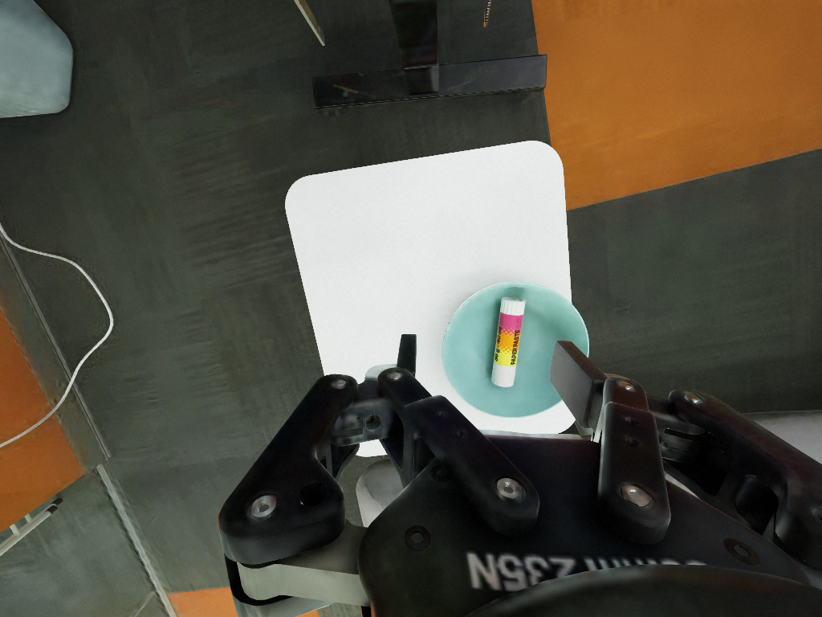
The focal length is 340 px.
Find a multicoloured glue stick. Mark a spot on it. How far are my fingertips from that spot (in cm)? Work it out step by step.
Where the fingertips would meet: at (482, 350), depth ≈ 17.0 cm
Multicoloured glue stick: at (507, 326), depth ≈ 42.8 cm
Ahead = object depth − fingertip depth = 42.8 − 17.0 = 25.8 cm
Right of the fingertips ≈ 8.6 cm
Down from the fingertips ≈ 0.2 cm
Total distance = √(ahead² + right² + down²) = √(25.8² + 8.6² + 0.2²) = 27.2 cm
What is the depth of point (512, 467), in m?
0.074
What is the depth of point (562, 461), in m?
0.085
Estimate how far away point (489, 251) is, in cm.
44.5
